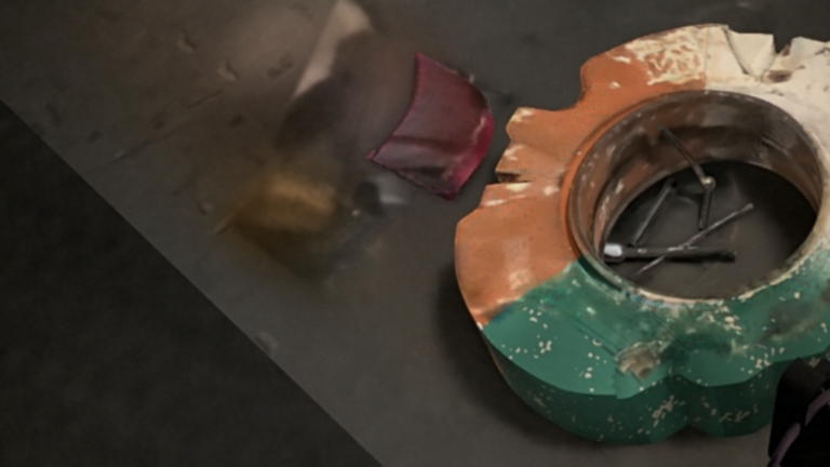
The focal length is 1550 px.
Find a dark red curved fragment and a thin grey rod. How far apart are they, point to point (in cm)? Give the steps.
Dark red curved fragment: pixel (450, 107), depth ≈ 200.9 cm
Thin grey rod: pixel (690, 241), depth ≈ 184.9 cm
Offset across the image ≈ 33.0 cm
Depth offset = 200.9 − 184.9 = 16.0 cm
Straight-line distance = √(offset across the image² + depth offset²) = √(33.0² + 16.0²) = 36.7 cm
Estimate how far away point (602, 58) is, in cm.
190.5
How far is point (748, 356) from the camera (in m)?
1.594
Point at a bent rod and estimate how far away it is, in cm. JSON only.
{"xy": [708, 181], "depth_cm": 185.3}
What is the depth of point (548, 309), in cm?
168.6
